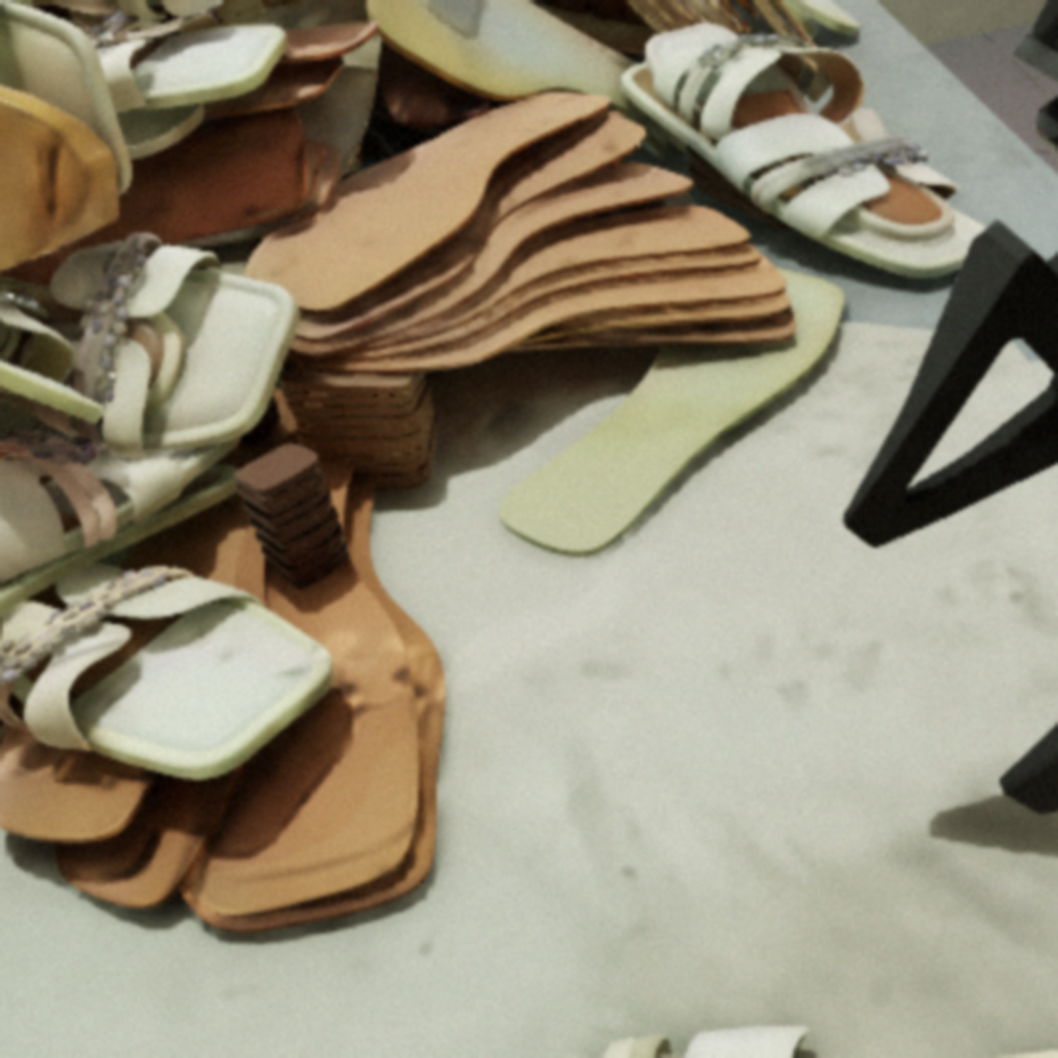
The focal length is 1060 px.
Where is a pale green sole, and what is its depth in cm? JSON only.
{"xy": [596, 517], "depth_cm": 42.7}
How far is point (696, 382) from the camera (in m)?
0.47
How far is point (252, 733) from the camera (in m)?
0.33
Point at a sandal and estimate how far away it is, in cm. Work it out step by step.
Position in the image: (710, 85)
Edge pixels: (653, 88), (854, 65)
Size in pixels = √((854 - 653)² + (88 - 65)²) = 202 px
Physical size ≈ 11.1 cm
Depth = focal length × physical size / size in pixels = 1060 × 11.1 / 202 = 58.2 cm
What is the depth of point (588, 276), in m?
0.49
